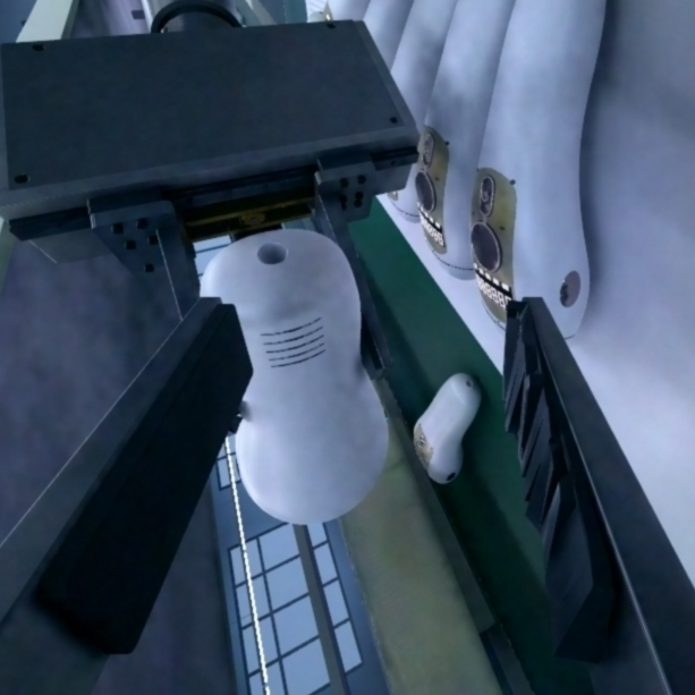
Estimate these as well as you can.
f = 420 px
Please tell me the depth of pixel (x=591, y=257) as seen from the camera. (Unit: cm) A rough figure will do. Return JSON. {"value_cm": 21}
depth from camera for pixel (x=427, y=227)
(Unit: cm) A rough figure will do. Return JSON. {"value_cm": 27}
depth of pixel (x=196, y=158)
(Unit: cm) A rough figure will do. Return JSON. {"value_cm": 17}
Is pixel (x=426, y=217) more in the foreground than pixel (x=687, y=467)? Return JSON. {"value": false}
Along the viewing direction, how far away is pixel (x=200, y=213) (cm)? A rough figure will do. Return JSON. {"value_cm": 19}
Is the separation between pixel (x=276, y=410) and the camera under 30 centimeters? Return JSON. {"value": true}
